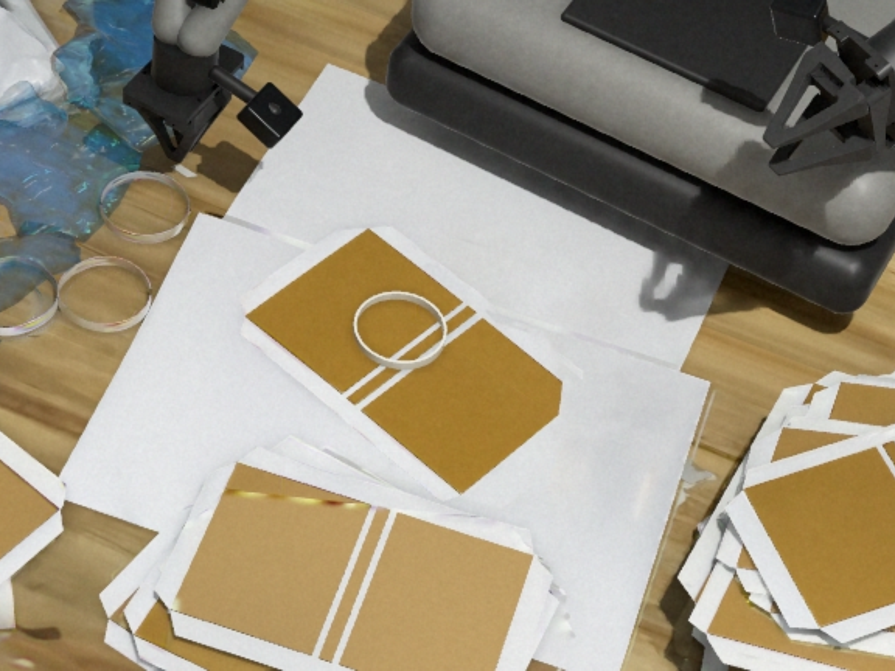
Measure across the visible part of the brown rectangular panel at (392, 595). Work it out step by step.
Real size ≈ 29.3 cm
Edges: (182, 531), (532, 638)
Apparent size = √((532 − 182)² + (638 − 531)²) = 366 px
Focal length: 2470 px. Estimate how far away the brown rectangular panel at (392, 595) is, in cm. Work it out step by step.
Distance from the camera = focal length × real size / apparent size = 2470 × 29.3 / 366 = 197.7 cm
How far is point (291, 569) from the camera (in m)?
1.96
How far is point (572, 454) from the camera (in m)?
2.10
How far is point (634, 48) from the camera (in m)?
2.15
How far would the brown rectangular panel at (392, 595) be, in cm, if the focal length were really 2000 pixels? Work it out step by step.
Distance from the camera = focal length × real size / apparent size = 2000 × 29.3 / 366 = 160.1 cm
